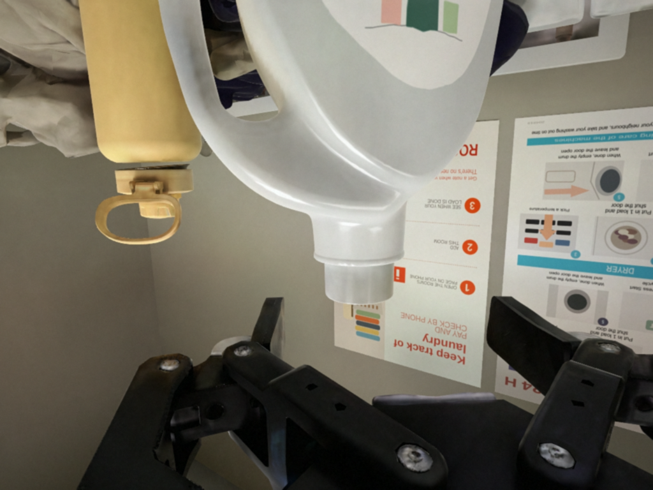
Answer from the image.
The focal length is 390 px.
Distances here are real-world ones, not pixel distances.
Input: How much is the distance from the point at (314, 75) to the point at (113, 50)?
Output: around 8.8 inches
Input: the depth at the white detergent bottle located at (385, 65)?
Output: around 7.4 inches
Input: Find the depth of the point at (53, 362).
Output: around 53.7 inches
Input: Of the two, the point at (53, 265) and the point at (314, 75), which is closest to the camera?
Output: the point at (314, 75)
